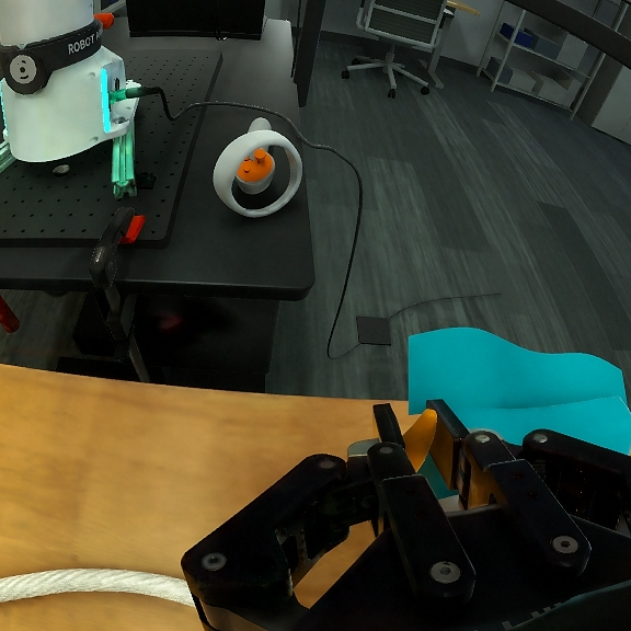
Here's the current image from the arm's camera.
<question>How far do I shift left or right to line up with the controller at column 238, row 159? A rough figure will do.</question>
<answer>5 in to the left</answer>
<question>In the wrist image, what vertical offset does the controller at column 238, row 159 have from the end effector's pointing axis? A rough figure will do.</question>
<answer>6 in up</answer>
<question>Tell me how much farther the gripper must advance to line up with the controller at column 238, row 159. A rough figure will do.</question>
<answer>9 in</answer>
